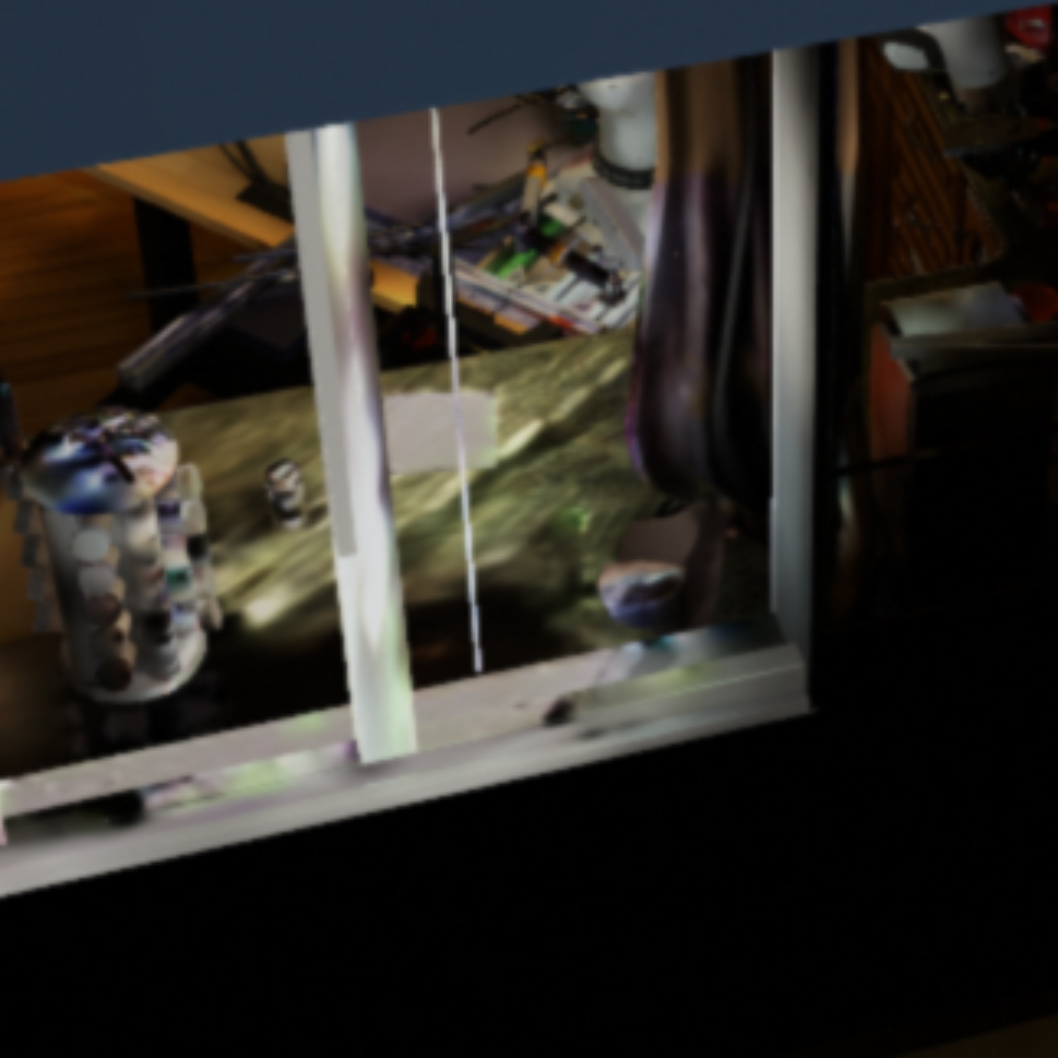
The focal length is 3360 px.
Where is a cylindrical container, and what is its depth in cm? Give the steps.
Pixel: (162, 604)
Edge pixels: (88, 409), (146, 700)
Apparent span = sqrt((146 - 88)^2 + (700 - 409)^2) = 297 px
Physical span: about 37.9 cm
Depth = focal length * physical span / apparent span = 3360 * 37.9 / 297 = 428.8 cm
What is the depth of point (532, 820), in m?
4.40
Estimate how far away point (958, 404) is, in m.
4.15
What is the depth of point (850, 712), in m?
4.46
